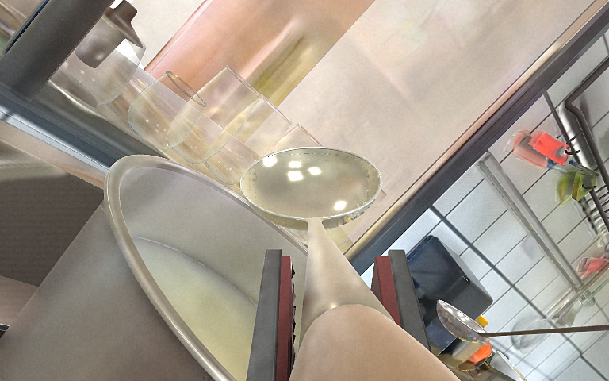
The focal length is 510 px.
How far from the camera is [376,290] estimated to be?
11.1 cm

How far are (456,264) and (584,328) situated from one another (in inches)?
20.39

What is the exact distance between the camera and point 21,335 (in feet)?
1.125

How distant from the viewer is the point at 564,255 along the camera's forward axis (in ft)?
4.474

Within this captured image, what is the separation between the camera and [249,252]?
1.942ft

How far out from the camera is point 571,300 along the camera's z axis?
149.5 centimetres

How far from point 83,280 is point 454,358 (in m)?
0.998

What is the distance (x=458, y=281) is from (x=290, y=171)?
658 mm

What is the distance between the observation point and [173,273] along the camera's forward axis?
0.510m

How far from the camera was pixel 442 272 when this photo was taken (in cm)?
101.2

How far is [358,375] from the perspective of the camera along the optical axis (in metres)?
0.043

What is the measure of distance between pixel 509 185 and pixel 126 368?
37.73 inches

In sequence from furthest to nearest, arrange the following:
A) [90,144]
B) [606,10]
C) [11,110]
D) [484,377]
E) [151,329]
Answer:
[484,377] → [606,10] → [90,144] → [11,110] → [151,329]

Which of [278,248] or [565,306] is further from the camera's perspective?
[565,306]

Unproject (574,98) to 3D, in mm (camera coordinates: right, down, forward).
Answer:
(529, -181, 1001)

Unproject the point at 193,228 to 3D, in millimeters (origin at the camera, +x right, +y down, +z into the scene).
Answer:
(-121, 42, 554)

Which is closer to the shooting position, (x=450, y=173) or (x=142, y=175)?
(x=142, y=175)
